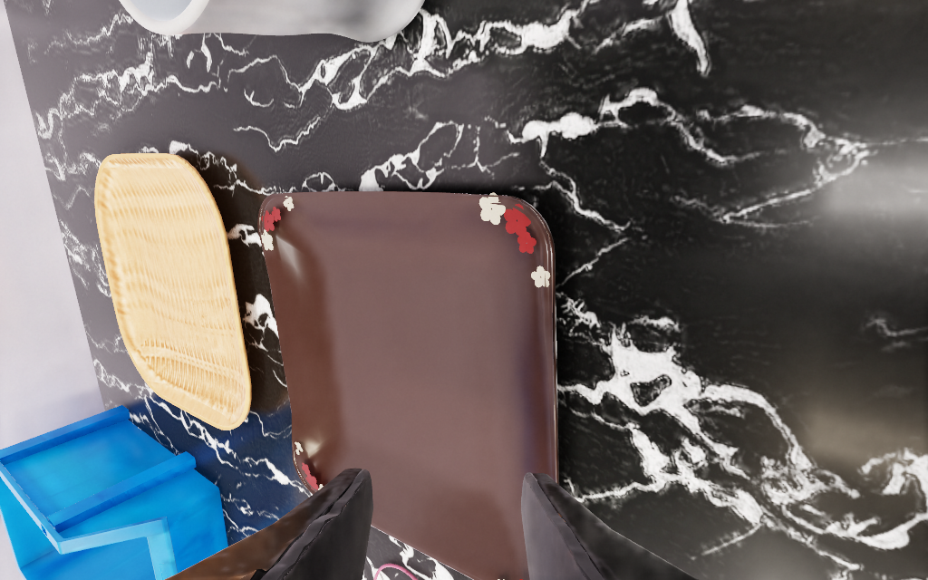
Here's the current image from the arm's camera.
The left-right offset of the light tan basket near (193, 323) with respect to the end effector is 20 centimetres left.
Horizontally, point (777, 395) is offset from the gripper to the right.
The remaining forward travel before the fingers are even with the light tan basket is 25 centimetres.
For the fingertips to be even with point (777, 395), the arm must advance 5 centimetres.
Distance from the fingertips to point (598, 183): 12 centimetres.
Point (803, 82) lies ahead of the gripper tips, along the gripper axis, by 8 centimetres.
